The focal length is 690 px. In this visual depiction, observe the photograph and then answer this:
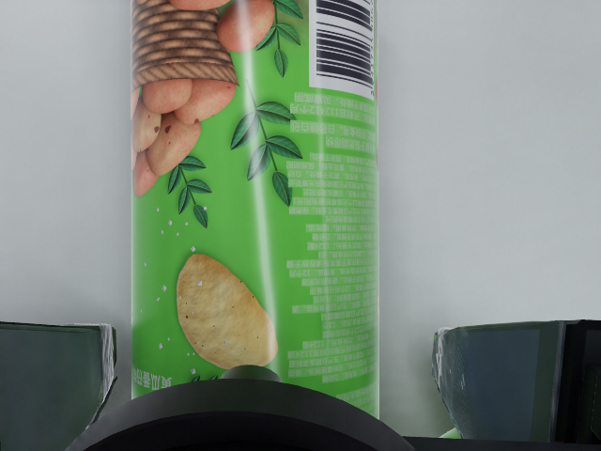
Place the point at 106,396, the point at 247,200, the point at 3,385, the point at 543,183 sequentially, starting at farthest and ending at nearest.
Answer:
the point at 543,183, the point at 106,396, the point at 247,200, the point at 3,385

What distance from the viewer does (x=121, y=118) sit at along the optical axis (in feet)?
0.717

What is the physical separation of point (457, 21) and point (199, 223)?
0.127 m

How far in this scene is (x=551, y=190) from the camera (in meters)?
0.236

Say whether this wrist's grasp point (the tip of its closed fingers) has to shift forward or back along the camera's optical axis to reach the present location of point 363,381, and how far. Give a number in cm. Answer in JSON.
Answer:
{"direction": "back", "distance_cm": 2.5}

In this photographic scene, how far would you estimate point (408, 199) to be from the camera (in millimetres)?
230

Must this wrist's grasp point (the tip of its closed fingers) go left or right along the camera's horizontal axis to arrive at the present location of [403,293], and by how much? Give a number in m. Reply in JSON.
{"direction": "right", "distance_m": 0.041}

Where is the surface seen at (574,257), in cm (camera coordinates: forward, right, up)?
(23.7, 9.4, -1.1)

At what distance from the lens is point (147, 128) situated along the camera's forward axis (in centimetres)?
16.7

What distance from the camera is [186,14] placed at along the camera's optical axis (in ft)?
0.521

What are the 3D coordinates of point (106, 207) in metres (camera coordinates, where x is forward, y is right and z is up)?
(0.218, -0.062, 0.006)

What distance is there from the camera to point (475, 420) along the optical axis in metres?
0.155

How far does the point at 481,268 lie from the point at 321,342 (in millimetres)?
93

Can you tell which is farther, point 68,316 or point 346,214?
point 68,316

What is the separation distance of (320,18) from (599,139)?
127mm

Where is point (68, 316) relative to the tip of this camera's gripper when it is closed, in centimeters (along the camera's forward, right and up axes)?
(2.2, -6.6, 0.5)

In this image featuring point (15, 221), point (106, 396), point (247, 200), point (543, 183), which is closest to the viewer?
point (247, 200)

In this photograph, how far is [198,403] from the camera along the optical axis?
81mm

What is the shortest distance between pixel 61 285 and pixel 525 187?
15.6cm

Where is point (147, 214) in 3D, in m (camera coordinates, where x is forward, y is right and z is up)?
(0.167, -0.037, 0.003)

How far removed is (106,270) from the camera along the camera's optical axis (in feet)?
0.715

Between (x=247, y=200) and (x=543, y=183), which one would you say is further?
(x=543, y=183)

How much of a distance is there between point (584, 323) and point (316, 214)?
0.212 feet

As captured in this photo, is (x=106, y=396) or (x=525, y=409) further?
(x=106, y=396)

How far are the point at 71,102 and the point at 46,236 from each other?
0.043m

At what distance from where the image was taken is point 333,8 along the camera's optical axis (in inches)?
6.40

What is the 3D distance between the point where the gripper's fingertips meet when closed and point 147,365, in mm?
41
